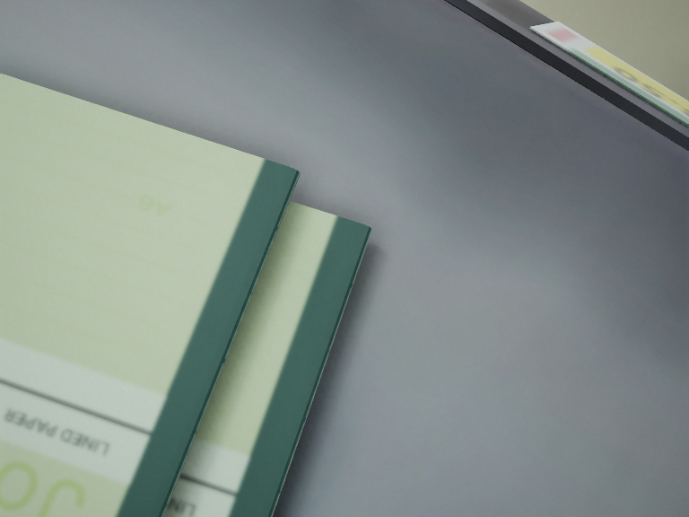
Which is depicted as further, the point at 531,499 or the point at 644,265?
the point at 644,265

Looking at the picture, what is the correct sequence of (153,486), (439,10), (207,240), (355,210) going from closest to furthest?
(153,486) → (207,240) → (355,210) → (439,10)

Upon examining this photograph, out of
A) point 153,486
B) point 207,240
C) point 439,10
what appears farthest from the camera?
point 439,10

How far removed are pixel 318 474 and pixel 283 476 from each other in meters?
0.011

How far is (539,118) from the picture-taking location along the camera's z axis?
310 mm

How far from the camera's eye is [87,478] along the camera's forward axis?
0.253 metres

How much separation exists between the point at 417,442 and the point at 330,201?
69 millimetres

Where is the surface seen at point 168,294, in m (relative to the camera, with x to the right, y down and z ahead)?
(-0.043, 0.009, 0.270)

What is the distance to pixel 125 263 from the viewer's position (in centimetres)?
27.3

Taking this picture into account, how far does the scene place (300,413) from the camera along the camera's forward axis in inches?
10.57

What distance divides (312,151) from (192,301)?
0.059m

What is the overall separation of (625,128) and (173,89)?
127 millimetres

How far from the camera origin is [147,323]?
267 millimetres

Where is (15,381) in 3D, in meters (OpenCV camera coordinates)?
(-0.077, 0.029, 0.261)

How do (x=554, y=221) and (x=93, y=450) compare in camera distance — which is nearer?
(x=93, y=450)

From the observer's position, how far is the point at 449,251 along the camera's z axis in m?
0.294

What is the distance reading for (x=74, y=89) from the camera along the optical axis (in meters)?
0.308

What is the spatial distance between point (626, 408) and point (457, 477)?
0.047 meters

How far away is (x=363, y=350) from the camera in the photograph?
283 mm

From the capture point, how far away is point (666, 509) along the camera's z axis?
271 mm

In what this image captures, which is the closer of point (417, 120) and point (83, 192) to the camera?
point (83, 192)

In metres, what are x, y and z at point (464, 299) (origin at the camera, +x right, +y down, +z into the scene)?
(0.031, 0.011, 0.289)

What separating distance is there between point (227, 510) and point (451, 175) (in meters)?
0.108
